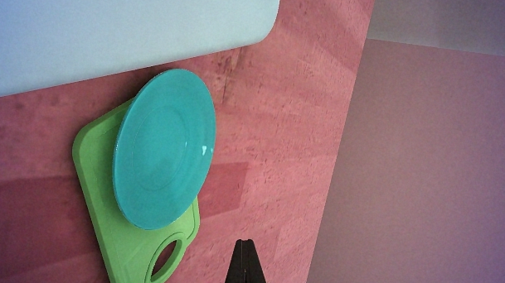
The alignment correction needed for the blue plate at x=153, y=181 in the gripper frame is 2.2 inches to the left and 1.3 inches down.
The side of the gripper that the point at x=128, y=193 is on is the left.
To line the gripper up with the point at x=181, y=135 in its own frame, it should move 1.6 inches to the left and 0.6 inches down.
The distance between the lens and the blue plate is 10.2 inches.
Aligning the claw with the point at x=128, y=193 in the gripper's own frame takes 2.5 inches to the left and 1.1 inches down.
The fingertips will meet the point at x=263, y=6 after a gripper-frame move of 0.2 inches to the right, 3.3 inches up and 0.6 inches forward.
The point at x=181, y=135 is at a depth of 10.9 inches.
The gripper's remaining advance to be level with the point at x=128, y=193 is 3.1 inches.
